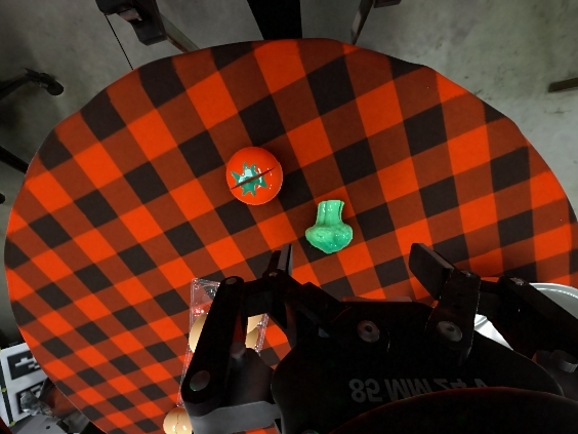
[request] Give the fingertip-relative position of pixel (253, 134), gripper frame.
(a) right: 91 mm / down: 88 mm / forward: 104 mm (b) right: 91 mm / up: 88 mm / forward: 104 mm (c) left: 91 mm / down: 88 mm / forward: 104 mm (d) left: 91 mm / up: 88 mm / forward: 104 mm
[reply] (d)
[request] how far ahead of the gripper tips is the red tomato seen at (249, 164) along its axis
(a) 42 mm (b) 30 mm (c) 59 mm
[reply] (c)
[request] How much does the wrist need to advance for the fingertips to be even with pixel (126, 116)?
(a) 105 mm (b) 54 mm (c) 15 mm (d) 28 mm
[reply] (a)
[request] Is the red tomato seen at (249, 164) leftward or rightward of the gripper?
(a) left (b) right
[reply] (a)
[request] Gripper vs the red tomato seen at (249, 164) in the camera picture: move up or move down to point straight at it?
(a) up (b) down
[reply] (a)
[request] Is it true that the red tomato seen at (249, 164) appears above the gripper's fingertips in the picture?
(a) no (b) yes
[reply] (b)
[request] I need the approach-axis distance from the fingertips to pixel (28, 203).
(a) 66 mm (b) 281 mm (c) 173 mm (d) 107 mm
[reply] (d)
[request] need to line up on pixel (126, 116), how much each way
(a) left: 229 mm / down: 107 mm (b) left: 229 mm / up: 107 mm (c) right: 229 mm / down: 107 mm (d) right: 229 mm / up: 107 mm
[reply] (b)
